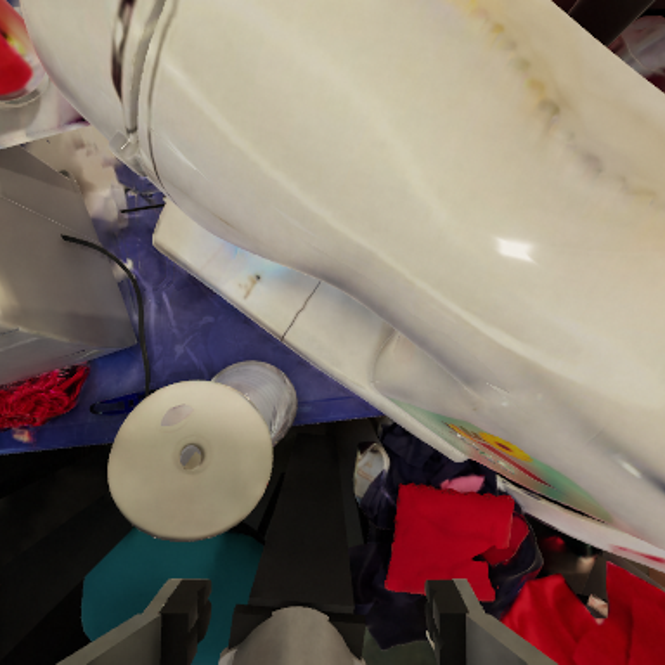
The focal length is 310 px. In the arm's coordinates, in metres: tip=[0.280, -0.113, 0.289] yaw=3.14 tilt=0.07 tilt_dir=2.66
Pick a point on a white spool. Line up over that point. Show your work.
White spool: pixel (219, 447)
Where the gripper would land: (323, 408)
Offset right in the image ≈ -0.077 m
Offset up in the image ≈ 0.013 m (measured in the arm's xy plane; from this camera angle, the point appears below the landing spot)
Image right, in the arm's axes = (cos(yaw), sin(yaw)) = (cos(3.14), sin(3.14)) = (-1.000, 0.002)
Image up, in the arm's axes = (-sin(yaw), cos(yaw)) = (-0.002, -1.000)
Move = offset right × image right + offset up × image up = -0.077 × (-1.000, 0.002) + 0.013 × (-0.002, -1.000) = (0.077, -0.013) m
New position = tip + move = (0.280, -0.113) + (0.077, -0.013) = (0.357, -0.126) m
Distance to move = √(0.077² + (-0.013)²) = 0.078 m
Already lined up (within 0.02 m)? 0.078 ≥ 0.02, so no
